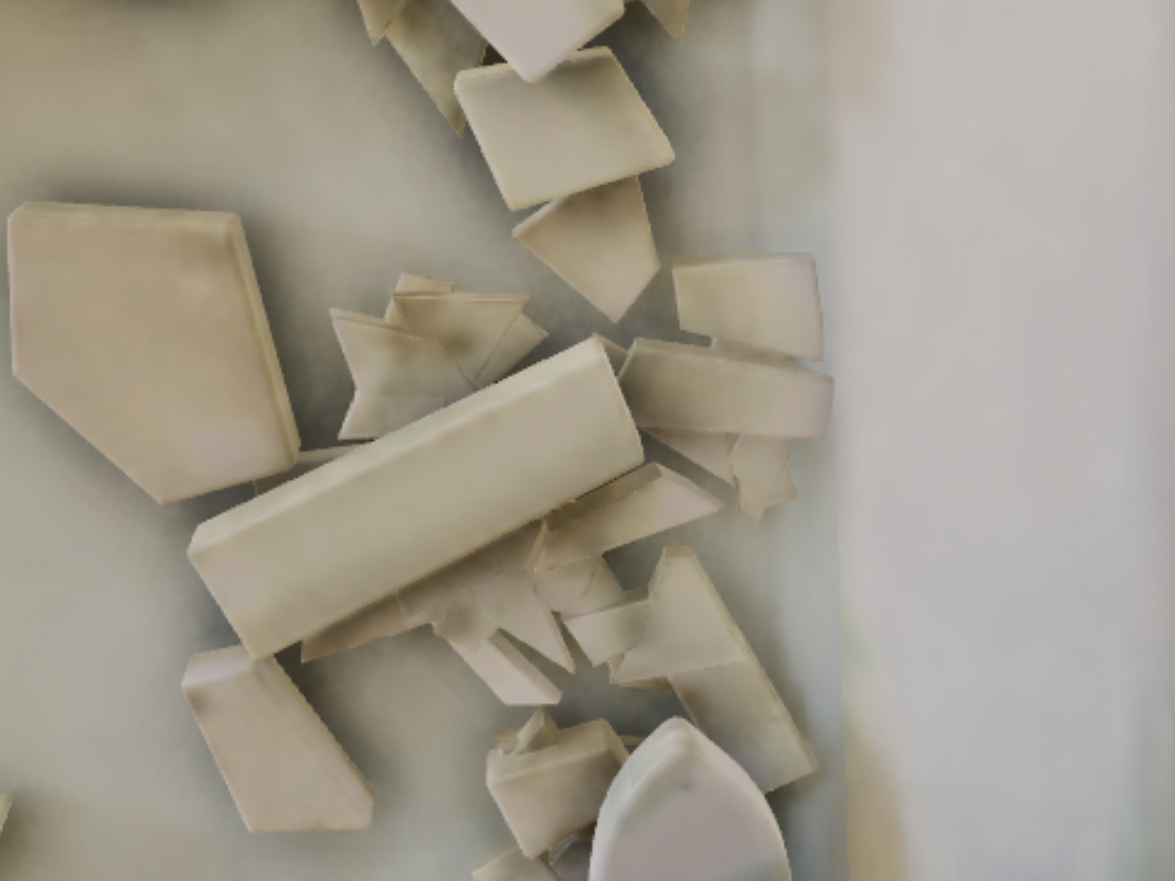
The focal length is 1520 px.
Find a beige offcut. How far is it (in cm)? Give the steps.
Pixel: (161, 367)
Endpoints: (102, 206), (181, 499)
Apparent span = √((181 − 102)² + (499 − 206)²) = 303 px
True span ≈ 1.8 cm
Distance from the camera = focal length × true span / apparent span = 1520 × 1.8 / 303 = 9.0 cm
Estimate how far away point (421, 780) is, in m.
0.103
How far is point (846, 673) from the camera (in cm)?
9.6
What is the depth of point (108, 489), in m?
0.096
